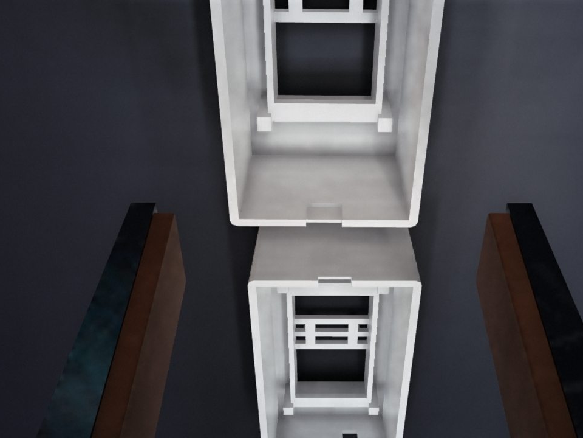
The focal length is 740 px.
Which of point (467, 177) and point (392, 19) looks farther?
point (467, 177)

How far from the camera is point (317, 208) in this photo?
0.15m

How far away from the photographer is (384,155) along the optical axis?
157mm

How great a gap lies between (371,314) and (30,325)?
0.09 metres

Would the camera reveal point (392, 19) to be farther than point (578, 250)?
No

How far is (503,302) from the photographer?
3.96 inches

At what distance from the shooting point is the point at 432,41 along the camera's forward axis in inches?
4.63

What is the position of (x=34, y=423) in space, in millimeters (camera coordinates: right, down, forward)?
(-78, 62, 228)

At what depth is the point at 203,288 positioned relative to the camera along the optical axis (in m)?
0.19

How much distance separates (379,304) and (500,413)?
2.48 inches

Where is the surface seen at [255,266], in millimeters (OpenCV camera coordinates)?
(-7, 10, 157)

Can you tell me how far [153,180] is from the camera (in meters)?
0.17

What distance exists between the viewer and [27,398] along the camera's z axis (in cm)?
22.0

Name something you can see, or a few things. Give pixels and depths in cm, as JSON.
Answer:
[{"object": "white open housing", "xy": [311, 169], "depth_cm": 15.4}]

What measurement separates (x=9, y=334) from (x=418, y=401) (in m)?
0.12

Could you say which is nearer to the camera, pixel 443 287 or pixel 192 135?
pixel 192 135

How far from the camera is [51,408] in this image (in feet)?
0.28

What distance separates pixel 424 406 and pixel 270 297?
66mm
